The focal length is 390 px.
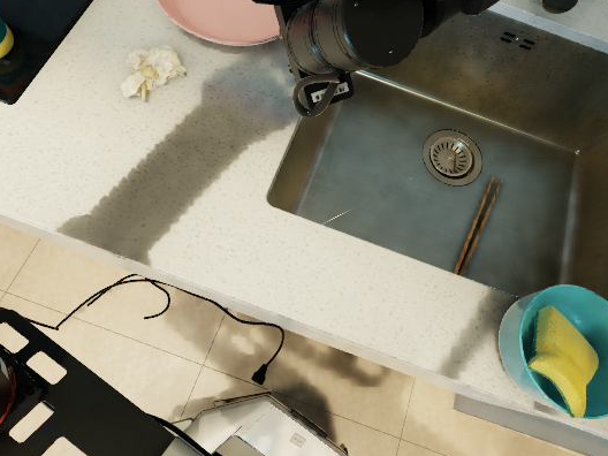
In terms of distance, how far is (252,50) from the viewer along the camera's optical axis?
1.532 feet

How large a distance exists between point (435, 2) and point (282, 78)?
0.250m

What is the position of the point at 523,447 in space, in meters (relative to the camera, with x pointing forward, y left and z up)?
(1.140, -0.642, -0.637)

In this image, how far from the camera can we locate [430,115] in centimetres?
71.1

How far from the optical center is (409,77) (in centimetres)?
69.6

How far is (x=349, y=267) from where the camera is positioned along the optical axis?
0.399 meters

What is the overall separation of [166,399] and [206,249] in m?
0.894

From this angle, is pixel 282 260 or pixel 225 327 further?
pixel 225 327

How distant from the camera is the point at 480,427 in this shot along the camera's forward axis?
45.20 inches

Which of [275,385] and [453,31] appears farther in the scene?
[275,385]

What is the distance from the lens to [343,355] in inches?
46.49

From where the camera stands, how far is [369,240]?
634 mm

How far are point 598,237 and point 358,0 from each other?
0.594 m

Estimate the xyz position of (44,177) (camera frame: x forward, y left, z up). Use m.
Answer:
(0.405, 0.258, 0.051)

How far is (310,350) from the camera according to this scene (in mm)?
1179

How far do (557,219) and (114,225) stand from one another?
2.260 ft

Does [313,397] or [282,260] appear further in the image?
[313,397]
